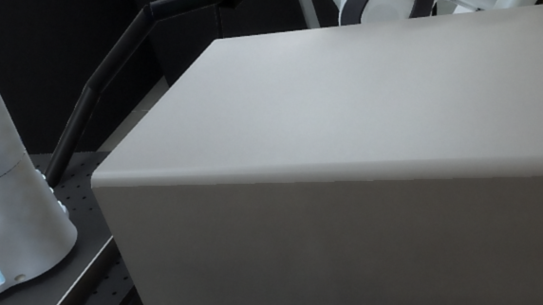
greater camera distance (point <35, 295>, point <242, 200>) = Point <35, 295>
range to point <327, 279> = 63 centimeters
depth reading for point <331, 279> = 63 centimeters
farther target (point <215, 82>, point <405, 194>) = Point <215, 82>
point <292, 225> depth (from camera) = 62 centimeters
